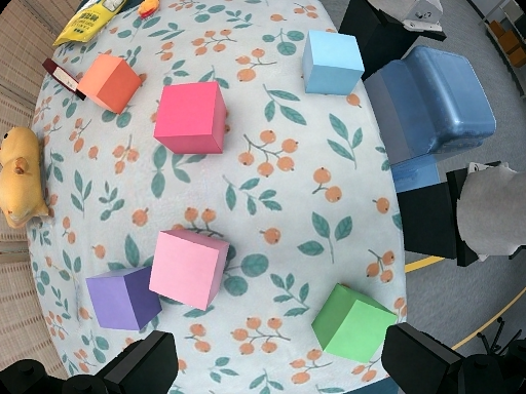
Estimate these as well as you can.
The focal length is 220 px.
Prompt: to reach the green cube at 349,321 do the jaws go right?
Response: yep

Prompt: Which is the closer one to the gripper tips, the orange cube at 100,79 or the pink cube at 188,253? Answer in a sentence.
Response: The pink cube is the nearer one.

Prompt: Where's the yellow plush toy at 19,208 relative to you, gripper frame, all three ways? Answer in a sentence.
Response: The fingertips need to go 16.2 inches to the left, 2.2 inches up and 4.8 inches forward.

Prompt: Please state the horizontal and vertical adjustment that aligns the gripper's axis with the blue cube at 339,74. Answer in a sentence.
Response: In gripper coordinates, pointing the fingers straight at the blue cube at 339,74 calls for a shift of 3.7 inches to the right and 9.5 inches up.

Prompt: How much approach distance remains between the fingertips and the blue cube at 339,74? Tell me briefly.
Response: About 5.9 inches.

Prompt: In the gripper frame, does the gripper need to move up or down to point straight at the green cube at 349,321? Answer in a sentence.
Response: In gripper coordinates, the vertical direction toward the green cube at 349,321 is down.

